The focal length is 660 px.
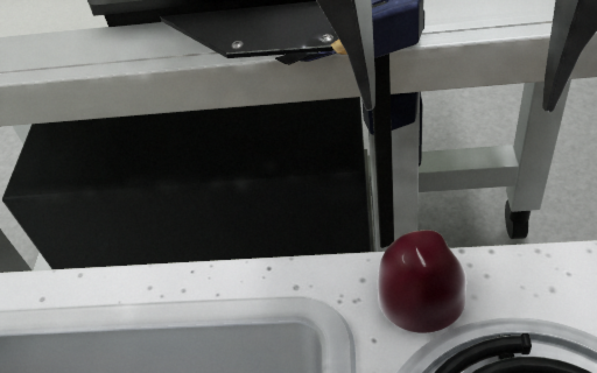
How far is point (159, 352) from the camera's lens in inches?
13.52

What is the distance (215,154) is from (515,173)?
1.424 ft

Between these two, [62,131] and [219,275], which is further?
[62,131]

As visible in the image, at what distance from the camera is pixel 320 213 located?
2.019ft

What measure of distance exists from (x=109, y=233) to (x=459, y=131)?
0.699m

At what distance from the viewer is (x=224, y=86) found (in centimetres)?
46.8

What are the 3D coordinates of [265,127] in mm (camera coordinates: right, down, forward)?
(-31, -56, 627)

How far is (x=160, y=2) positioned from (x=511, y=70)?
9.93 inches

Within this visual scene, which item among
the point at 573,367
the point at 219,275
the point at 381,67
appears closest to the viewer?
the point at 573,367

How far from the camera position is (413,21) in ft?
1.356

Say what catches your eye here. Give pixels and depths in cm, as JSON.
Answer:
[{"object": "dark red toy food", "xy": [408, 271], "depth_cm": 29.1}]

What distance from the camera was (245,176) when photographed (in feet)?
1.932

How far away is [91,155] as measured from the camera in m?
0.632

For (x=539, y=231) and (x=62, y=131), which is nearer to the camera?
(x=62, y=131)

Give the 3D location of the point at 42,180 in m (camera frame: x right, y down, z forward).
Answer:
(-0.239, -0.006, 0.618)

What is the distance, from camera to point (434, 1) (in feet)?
1.542

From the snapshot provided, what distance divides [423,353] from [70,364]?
0.617 ft

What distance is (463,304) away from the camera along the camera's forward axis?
31.2cm
